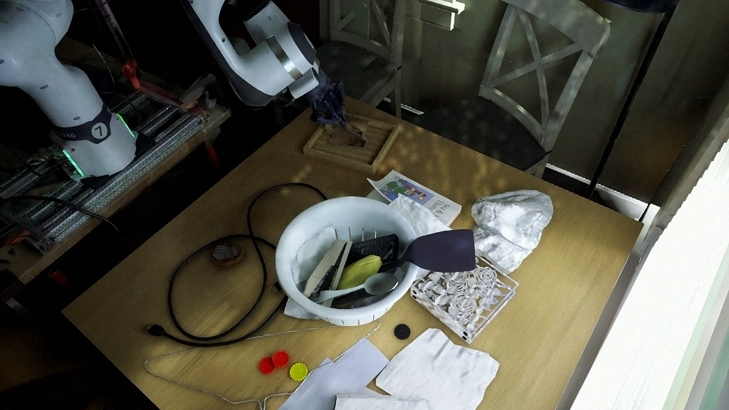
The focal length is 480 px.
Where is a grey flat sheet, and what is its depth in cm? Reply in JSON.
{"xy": [363, 358], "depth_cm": 90.5}
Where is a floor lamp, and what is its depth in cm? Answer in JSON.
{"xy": [625, 4], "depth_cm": 72.7}
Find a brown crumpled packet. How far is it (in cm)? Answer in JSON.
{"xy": [342, 138], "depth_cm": 128.9}
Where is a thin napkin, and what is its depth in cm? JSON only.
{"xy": [436, 366], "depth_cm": 88.4}
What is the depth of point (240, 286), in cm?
102.3
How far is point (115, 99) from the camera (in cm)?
136.0
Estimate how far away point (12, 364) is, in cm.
173.1
